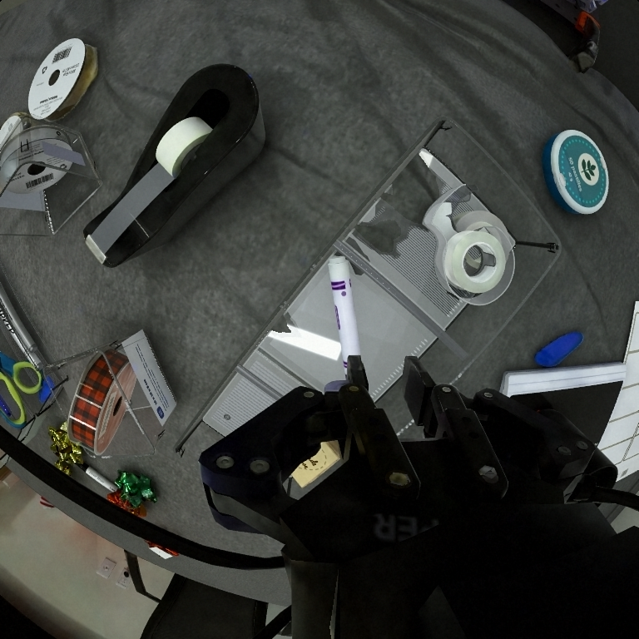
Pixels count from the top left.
does the clear holder @ (32, 219) sit further than 9 cm away from the lens
Return a boolean.
=> True
please estimate depth for the black tape dispenser @ (236, 139)
I need it in cm. Leave out the unit.
=> 16.1
Which has the larger depth value, the green gift bow @ (142, 487) or the spot at (560, 176)?
=> green gift bow @ (142, 487)
Which of the white tape roll @ (482, 294) and the spot at (115, 469) is the camera farther from?
=> spot at (115, 469)
